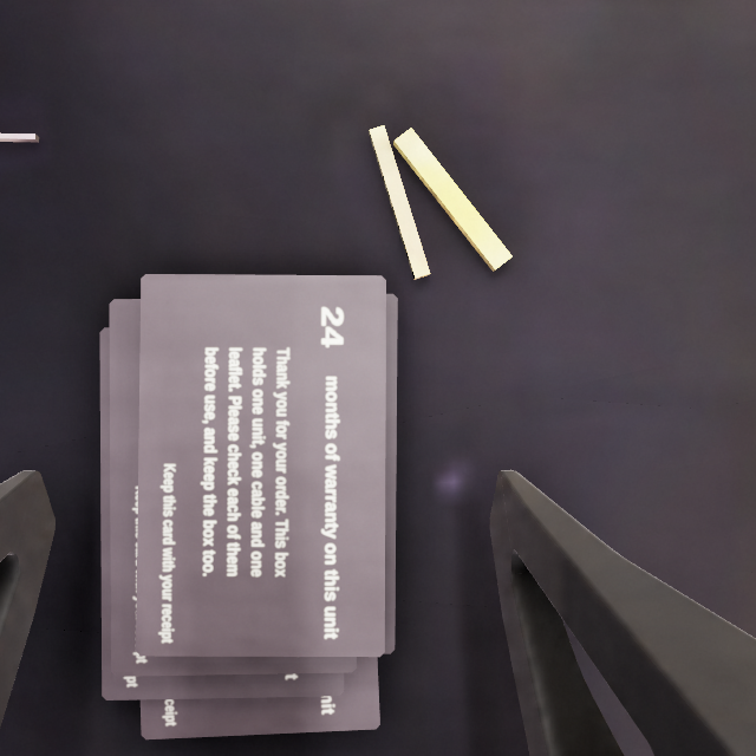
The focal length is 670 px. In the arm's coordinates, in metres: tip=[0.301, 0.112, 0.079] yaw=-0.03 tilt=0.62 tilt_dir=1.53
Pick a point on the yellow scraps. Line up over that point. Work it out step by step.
Yellow scraps: pixel (408, 144)
Going straight down, the gripper lands at: (278, 482)
Offset right in the image: about 0.030 m
Offset up in the image: about 0.077 m
Image right, in the arm's axes = (cos(yaw), sin(yaw)) = (cos(-0.03), sin(-0.03)) = (1.000, -0.030)
Image up, in the arm's axes = (-sin(yaw), cos(yaw)) = (0.030, 1.000)
Move = offset right * image right + offset up * image up = 0.030 * (1.000, -0.030) + 0.077 * (0.030, 1.000) = (0.032, 0.076) m
New position = tip + move = (0.301, 0.112) + (0.032, 0.076) = (0.333, 0.188) m
Length of the move = sqrt(0.032^2 + 0.076^2) = 0.082 m
Lined up already (within 0.02 m)? 0.082 >= 0.02, so no
